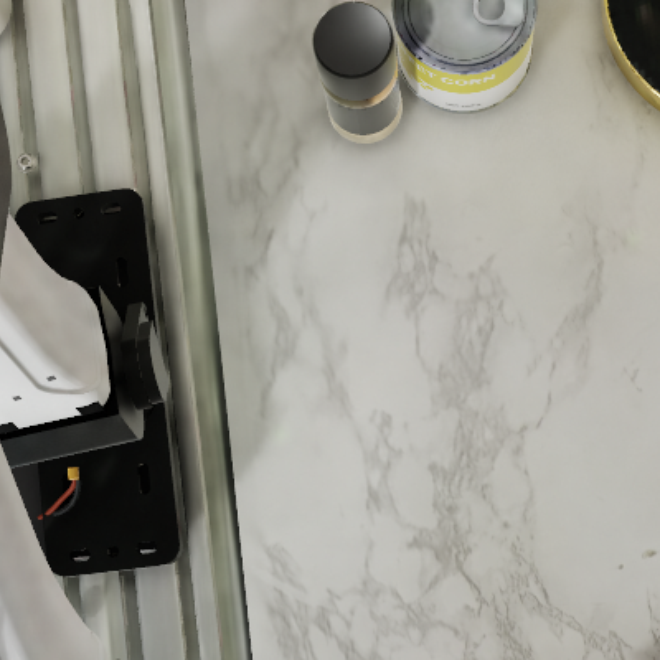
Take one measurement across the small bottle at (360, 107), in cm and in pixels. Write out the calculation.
Actual size ≈ 3.8 cm
Opposite edges: (330, 115), (400, 97)
Size in pixels = √((400 - 330)² + (115 - 97)²) = 72 px
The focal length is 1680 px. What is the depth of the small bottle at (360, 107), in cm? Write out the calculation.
Distance = focal length · actual size / size in pixels = 1680 · 3.8 / 72 = 88.7 cm
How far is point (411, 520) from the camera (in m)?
0.876
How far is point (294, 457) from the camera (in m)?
0.886
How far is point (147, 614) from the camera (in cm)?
87.9
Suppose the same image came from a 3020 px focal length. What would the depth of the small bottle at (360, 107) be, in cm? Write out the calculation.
Distance = focal length · actual size / size in pixels = 3020 · 3.8 / 72 = 159.4 cm
